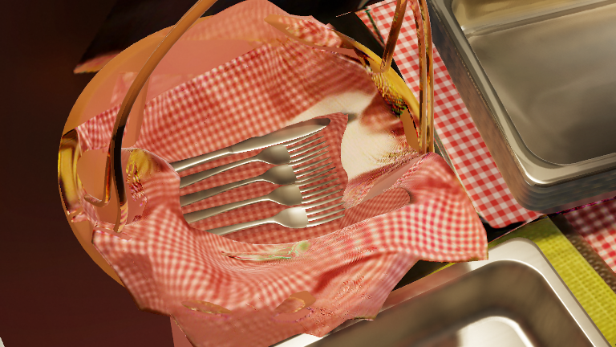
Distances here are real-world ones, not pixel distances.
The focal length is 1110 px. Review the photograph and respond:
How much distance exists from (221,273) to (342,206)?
0.544 ft

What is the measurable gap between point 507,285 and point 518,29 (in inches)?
12.32

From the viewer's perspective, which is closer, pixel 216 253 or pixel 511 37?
pixel 216 253

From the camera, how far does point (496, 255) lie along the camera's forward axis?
0.954m

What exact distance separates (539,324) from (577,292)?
0.061 meters

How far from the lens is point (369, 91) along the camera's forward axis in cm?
104.5

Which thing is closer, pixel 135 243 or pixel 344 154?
pixel 135 243

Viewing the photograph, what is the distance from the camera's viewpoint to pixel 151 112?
1046 millimetres

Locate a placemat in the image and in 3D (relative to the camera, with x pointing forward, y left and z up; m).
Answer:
(590, 259), at (1.030, -0.262, -0.079)

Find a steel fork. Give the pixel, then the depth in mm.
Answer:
[284, 176], 1044 mm

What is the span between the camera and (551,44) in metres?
1.145

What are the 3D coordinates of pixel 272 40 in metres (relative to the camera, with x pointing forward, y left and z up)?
(1.074, 0.035, 0.128)

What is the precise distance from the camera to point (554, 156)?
1061 mm

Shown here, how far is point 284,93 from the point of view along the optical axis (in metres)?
1.073

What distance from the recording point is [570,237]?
1043mm

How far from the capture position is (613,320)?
0.991 m

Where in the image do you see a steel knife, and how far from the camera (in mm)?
[288,136], 1071 mm

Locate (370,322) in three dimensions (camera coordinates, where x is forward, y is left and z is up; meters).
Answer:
(0.917, -0.052, -0.123)

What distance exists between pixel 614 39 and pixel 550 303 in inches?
13.56

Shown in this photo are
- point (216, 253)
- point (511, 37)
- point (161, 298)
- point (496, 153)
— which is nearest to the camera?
point (161, 298)
